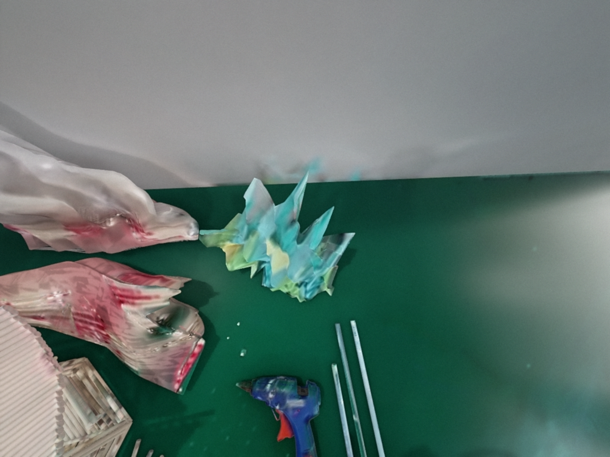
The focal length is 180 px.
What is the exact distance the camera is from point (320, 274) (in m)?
0.29

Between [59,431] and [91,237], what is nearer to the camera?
[59,431]

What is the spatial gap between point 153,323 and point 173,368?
7.2 cm

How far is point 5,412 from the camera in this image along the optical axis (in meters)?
0.15

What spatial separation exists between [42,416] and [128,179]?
9.24 inches

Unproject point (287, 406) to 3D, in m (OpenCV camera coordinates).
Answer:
(-0.024, 0.239, 0.246)

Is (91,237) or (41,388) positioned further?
(91,237)

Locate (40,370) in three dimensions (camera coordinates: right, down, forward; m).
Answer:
(-0.235, 0.127, 0.163)

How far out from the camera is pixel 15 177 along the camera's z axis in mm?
194

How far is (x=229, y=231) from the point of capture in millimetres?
271

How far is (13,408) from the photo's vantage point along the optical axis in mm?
150

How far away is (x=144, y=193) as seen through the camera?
0.25 meters

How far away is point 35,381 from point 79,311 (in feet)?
0.31

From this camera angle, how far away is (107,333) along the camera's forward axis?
0.765 ft

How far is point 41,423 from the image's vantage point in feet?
0.49

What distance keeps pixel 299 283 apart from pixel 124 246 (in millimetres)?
275

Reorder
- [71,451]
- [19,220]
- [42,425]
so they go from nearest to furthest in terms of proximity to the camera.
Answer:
1. [42,425]
2. [71,451]
3. [19,220]

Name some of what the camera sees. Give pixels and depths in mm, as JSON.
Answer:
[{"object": "translucent glue stick", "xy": [337, 385], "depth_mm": 279}, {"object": "crumpled turquoise sculpture", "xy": [256, 230], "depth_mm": 278}, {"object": "blue hot glue gun", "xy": [307, 398], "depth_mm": 252}, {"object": "crumpled plastic bag", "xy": [127, 318], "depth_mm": 223}]
